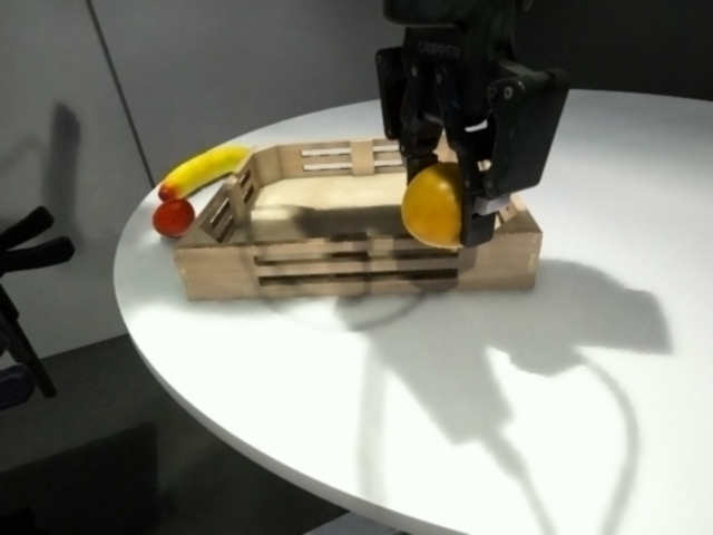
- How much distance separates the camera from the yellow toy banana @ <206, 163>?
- Approximately 620 millimeters.
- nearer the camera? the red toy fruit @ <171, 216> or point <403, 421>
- Point <403, 421>.
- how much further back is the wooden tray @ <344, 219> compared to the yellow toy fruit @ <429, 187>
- Approximately 225 millimeters.
